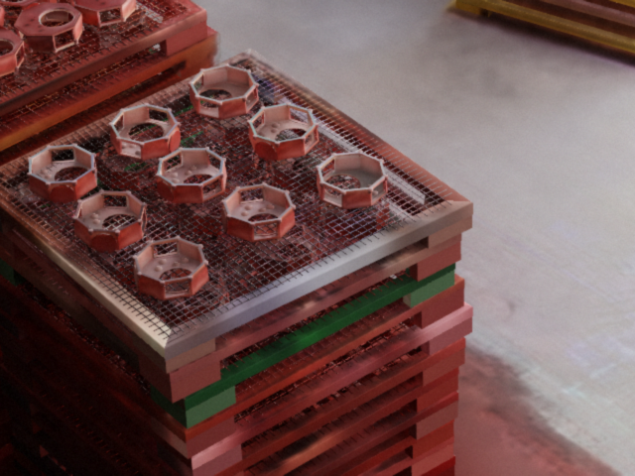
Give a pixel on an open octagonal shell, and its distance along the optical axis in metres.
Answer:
[85, 230], 4.330 metres

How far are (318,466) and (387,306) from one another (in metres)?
0.30

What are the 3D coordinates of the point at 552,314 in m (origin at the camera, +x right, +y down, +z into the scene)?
(0.490, 0.160, 5.401)

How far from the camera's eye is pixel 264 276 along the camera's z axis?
4.35 m

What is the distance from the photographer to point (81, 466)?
470.5 cm

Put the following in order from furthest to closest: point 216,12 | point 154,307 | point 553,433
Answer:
point 216,12
point 553,433
point 154,307

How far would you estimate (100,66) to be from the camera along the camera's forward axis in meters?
4.71

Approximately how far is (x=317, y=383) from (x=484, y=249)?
1245 millimetres

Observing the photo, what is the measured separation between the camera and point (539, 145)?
5.89 metres

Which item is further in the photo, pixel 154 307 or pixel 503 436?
pixel 503 436

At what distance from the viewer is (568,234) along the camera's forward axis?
562.2cm

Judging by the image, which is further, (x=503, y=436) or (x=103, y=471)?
(x=503, y=436)

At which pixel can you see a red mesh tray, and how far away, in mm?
(179, 21), 4792 mm

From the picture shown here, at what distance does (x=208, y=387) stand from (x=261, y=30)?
2.19m

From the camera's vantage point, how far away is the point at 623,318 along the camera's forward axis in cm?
538.9

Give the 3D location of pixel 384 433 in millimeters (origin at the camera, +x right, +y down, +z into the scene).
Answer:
(118, 346, 4573)

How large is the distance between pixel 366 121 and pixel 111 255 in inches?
68.26

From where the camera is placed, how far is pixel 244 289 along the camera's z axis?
13.919ft

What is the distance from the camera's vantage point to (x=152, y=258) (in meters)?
4.30

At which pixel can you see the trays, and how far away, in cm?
(322, 325), 435.1 cm
